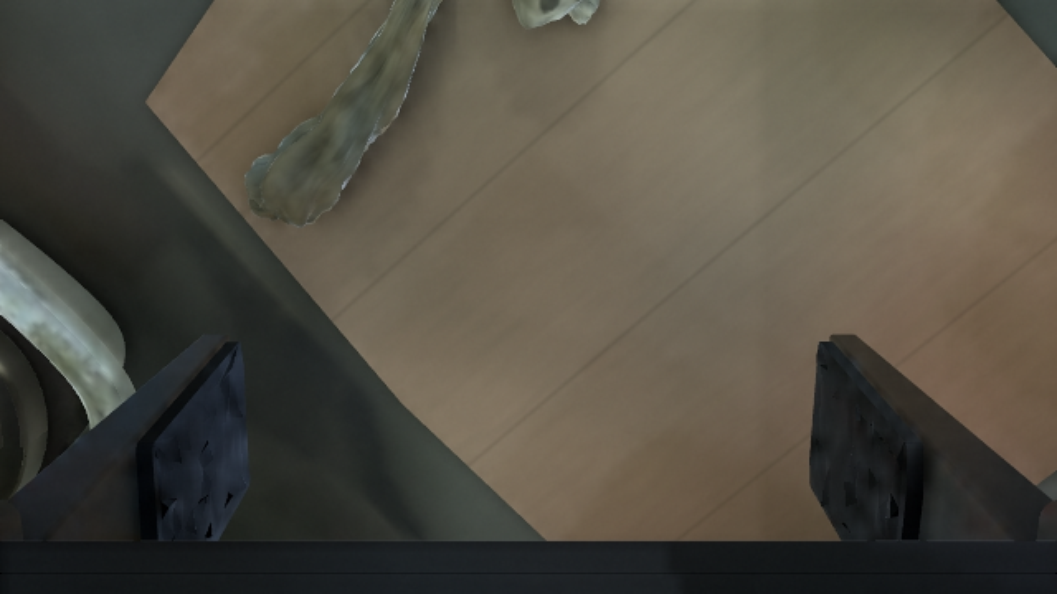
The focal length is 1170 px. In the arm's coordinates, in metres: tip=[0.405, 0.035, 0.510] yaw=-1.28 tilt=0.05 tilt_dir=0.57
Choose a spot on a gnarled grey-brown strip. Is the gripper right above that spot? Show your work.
Gnarled grey-brown strip: at (331, 152)
Spot straight below the gripper: (540, 168)
Gap right in the image ≈ -0.097 m
Gap up in the image ≈ 0.010 m
Image right, in the arm's axes = (cos(yaw), sin(yaw)) = (cos(-1.28), sin(-1.28)) = (0.287, -0.958)
Image up, in the arm's axes = (-sin(yaw), cos(yaw)) = (0.958, 0.287)
Move = gap right × image right + gap up × image up = -0.097 × (0.287, -0.958) + 0.010 × (0.958, 0.287) = (-0.018, 0.096) m
Goal = tip + move = (0.405, 0.035) + (-0.018, 0.096) = (0.387, 0.131) m
Length of the move = √((-0.018)² + 0.096²) = 0.098 m
Lined up (within 0.02 m)? 0.098 ≥ 0.02, so no
